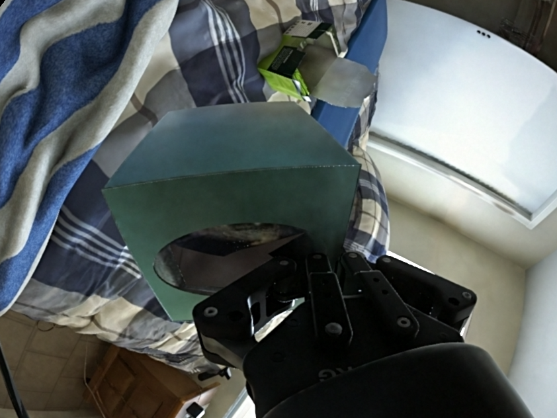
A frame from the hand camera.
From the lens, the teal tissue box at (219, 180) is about 9.3 centimeters away.
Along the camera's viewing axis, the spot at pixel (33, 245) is 15.7 centimeters out.
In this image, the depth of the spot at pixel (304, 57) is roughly 41.5 centimeters.
